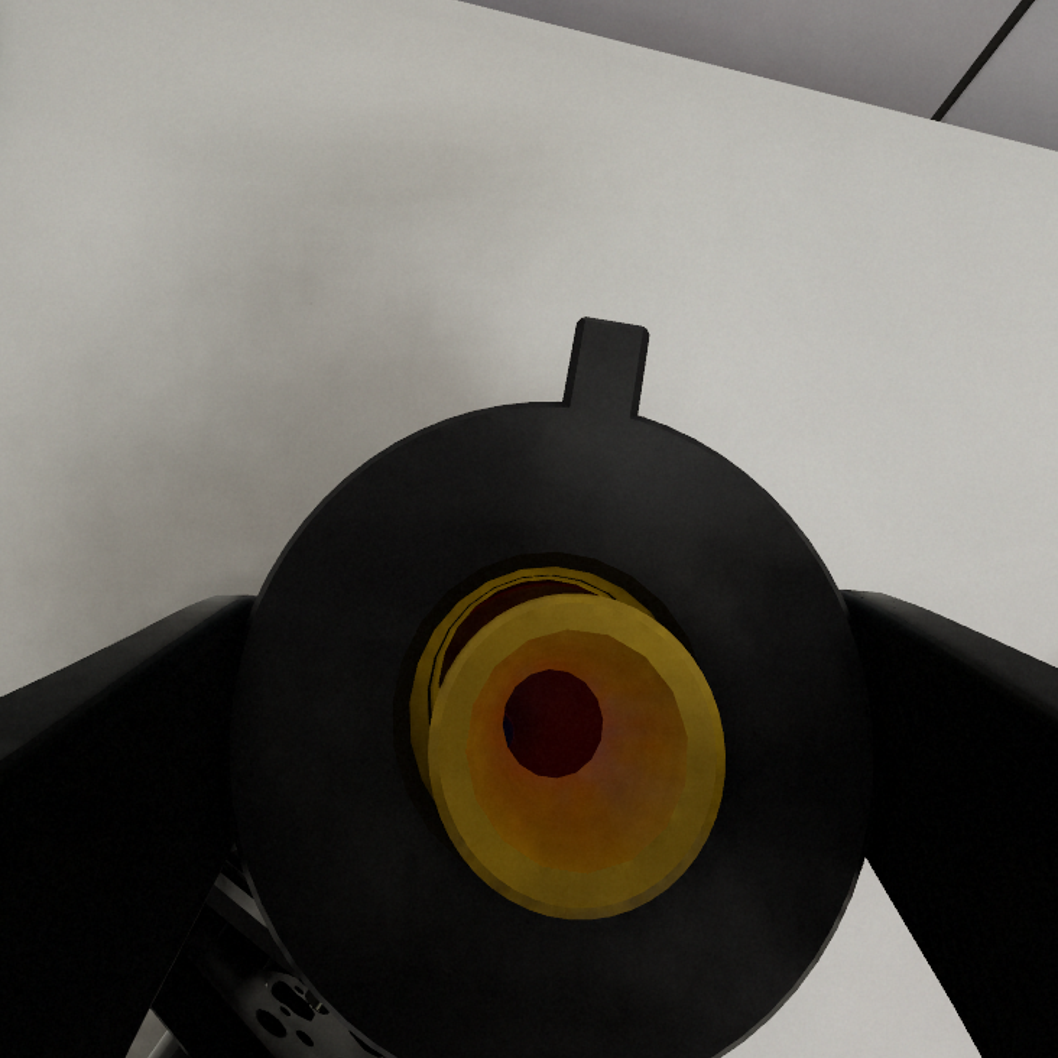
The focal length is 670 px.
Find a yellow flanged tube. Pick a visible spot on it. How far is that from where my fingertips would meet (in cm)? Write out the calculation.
Where the fingertips would meet: at (546, 658), depth ≈ 8.5 cm
Yellow flanged tube: at (665, 791), depth ≈ 4.8 cm
Forward = object depth - fingertip depth = 4.8 - 8.5 = -3.7 cm
Right of the fingertips ≈ 0.7 cm
Down from the fingertips ≈ -0.2 cm
Distance = √(forward² + right² + down²) = √((-3.7)² + 0.7² + (-0.2)²) = 3.8 cm
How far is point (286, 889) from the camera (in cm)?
6.5
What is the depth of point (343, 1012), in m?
0.063
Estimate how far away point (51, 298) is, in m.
0.224
